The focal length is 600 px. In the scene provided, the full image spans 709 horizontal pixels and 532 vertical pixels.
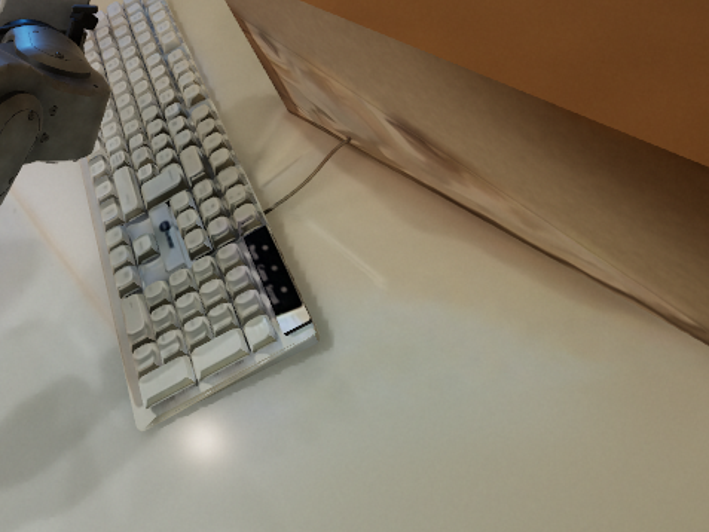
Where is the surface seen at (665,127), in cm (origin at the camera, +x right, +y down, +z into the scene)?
(11.8, -5.4, 24.1)

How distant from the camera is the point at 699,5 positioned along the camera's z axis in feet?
0.883

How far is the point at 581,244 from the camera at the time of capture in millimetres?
346

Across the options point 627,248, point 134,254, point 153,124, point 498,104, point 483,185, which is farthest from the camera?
point 153,124

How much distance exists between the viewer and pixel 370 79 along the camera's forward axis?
0.346m

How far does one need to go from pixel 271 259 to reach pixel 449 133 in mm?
141

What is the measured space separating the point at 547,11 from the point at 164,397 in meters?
0.299

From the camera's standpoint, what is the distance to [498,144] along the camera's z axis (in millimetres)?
314

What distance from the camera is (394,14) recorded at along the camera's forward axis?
0.991ft

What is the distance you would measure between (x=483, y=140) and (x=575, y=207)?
0.187 feet

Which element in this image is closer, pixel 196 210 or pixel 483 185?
pixel 483 185

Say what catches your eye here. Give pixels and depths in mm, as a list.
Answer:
- brown box [534,64]: 268 mm
- white keyboard [180,275]: 401 mm

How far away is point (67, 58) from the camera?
0.966ft

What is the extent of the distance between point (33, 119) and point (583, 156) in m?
0.250

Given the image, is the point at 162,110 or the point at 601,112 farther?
the point at 162,110

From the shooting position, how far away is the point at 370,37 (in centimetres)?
30.7

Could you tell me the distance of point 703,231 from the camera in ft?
0.864

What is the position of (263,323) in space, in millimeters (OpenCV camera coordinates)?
(-56, 35, 369)
